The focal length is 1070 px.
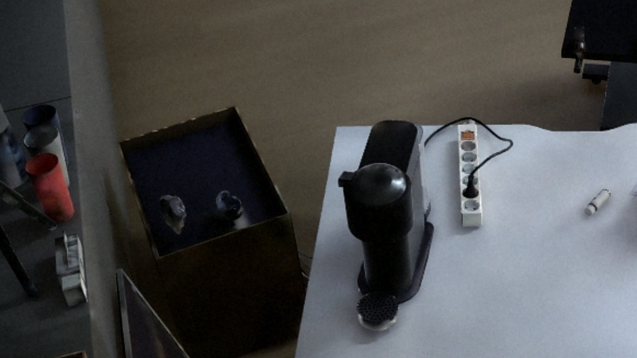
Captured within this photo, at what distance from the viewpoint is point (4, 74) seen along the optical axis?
3.00 m

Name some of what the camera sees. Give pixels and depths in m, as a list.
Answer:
- big carton (248, 263): 2.955 m
- black coffee machine (371, 207): 2.055 m
- red cup (46, 176): 2.403 m
- leaning screen (140, 345): 2.624 m

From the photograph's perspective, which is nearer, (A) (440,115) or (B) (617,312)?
(B) (617,312)

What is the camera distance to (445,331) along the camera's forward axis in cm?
218.6

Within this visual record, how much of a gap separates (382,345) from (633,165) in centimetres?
78.3

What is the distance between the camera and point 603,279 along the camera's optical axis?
2240 mm

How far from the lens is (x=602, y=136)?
8.498 ft

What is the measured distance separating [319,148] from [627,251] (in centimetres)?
172.9

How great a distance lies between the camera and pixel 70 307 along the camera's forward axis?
2290mm

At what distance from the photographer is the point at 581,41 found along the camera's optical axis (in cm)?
275.7

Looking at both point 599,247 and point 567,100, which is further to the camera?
point 567,100

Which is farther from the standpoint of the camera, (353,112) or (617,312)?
(353,112)

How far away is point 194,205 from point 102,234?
0.32 meters

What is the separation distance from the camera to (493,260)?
7.616ft

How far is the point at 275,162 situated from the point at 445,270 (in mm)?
1602

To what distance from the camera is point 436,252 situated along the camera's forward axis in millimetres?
2360

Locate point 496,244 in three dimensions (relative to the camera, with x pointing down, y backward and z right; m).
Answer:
(0.146, -2.356, 0.394)

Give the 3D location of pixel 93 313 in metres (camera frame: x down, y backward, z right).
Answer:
(0.290, -2.314, -0.483)
